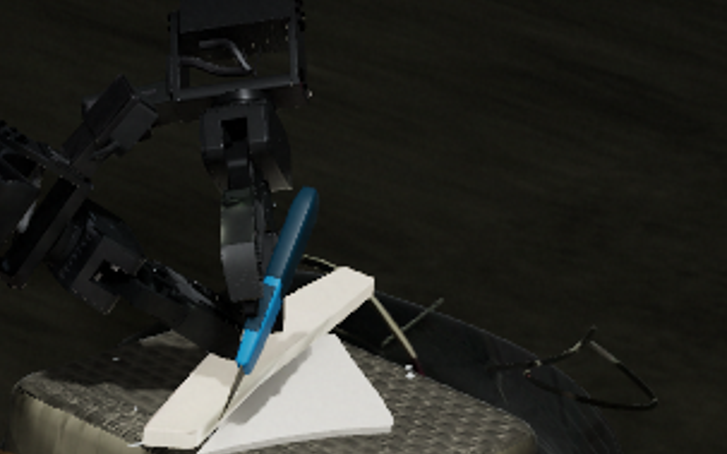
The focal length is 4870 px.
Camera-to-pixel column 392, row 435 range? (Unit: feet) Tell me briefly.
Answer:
Estimated at 12.2 feet.
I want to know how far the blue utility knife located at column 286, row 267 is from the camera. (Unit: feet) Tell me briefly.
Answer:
Estimated at 12.0 feet.
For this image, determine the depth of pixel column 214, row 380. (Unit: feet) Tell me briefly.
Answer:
Looks like 12.2 feet.
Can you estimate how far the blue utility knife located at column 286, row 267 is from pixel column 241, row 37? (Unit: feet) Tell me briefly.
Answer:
0.7 feet
